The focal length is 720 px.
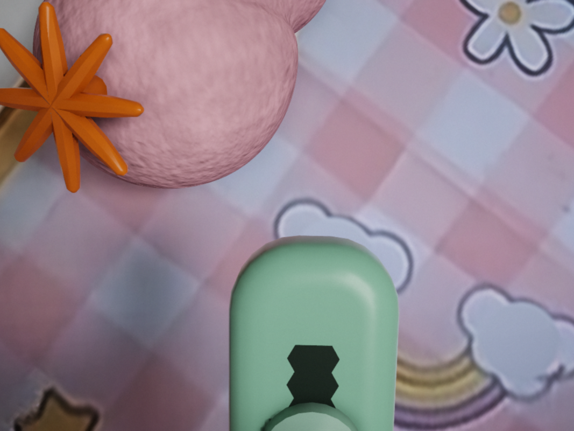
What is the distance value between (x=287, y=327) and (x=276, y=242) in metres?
0.013

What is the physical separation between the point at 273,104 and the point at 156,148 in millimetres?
31

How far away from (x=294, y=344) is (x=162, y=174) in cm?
9.1

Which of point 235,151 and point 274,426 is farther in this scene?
point 235,151

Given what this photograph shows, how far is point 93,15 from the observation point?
16.7 centimetres

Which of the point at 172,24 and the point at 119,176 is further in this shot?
the point at 119,176

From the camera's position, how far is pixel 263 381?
0.103 meters

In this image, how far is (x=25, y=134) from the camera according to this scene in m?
0.164

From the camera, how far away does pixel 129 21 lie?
0.165 meters

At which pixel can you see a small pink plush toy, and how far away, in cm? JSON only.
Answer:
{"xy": [93, 68], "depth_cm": 15.1}

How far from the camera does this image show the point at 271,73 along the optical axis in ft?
0.585

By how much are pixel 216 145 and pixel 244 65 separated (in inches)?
0.81

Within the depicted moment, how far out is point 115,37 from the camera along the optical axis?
16.5cm

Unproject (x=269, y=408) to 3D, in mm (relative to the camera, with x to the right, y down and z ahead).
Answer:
(-3, 27, 103)

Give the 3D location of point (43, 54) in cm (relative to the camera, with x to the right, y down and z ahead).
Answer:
(-5.1, -3.4, 15.3)

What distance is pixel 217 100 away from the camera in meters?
0.171

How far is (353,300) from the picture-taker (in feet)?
0.331

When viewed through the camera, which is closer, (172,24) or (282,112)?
(172,24)
